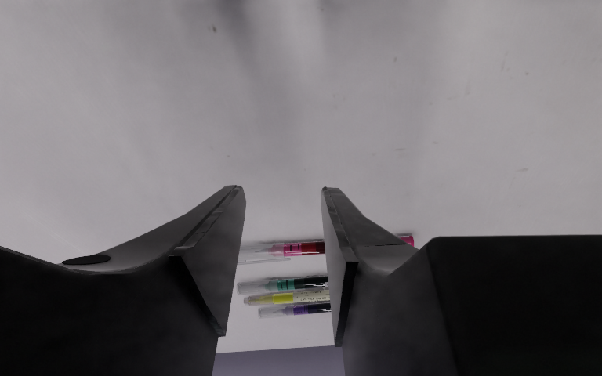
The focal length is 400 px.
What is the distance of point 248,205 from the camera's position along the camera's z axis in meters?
0.277

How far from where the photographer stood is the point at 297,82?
19.0 centimetres

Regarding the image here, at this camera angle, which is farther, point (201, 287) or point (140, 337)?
point (201, 287)

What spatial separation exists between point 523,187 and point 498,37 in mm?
129

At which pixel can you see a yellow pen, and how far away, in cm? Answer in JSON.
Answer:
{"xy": [288, 296], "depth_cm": 40.6}

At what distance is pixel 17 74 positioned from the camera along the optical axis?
18.3 centimetres

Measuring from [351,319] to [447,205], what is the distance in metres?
0.209

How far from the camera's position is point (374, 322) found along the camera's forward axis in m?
0.064

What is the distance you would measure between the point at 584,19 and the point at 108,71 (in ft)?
0.676

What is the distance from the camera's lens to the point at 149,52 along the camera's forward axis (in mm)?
175

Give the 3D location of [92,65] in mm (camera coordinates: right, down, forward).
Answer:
(-93, -55, 180)

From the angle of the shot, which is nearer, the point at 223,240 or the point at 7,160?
the point at 223,240

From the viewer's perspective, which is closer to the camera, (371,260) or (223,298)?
(371,260)

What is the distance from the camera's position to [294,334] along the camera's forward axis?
539 millimetres

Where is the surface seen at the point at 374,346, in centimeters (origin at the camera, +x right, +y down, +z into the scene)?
(1.2, 2.6, 6.6)

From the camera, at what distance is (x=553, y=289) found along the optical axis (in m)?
0.033

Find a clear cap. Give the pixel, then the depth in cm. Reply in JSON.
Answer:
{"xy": [254, 252], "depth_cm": 31.6}

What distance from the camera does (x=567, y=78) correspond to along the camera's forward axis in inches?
7.52

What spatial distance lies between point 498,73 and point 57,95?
21.0cm
